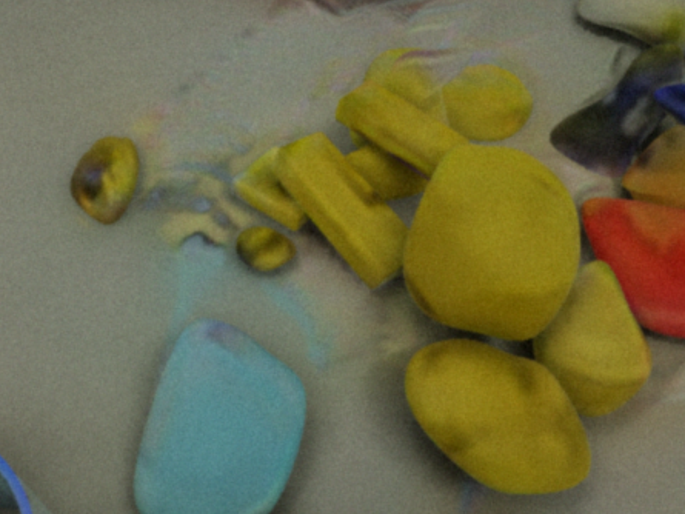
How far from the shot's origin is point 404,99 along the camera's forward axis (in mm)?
378

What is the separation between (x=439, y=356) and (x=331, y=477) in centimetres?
7.7

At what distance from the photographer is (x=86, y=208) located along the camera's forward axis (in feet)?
1.024

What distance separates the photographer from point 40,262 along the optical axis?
0.278 meters

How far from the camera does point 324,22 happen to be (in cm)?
53.8

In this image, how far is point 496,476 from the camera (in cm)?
23.0

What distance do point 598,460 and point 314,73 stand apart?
1.159 ft

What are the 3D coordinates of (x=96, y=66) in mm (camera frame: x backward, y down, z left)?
(-425, -160, 217)

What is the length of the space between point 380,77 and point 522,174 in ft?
0.695

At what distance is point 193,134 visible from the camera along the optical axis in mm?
392

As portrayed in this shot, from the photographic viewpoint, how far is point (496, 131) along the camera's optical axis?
17.99 inches

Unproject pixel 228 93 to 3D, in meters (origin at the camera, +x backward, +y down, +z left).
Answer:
(-0.436, -0.128, 0.104)

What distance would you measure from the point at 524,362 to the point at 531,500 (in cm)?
6.6

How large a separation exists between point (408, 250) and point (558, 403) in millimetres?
102

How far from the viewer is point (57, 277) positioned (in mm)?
274

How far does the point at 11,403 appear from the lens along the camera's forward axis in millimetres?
214

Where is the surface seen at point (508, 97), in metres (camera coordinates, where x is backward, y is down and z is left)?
(-0.481, -0.110, -0.107)
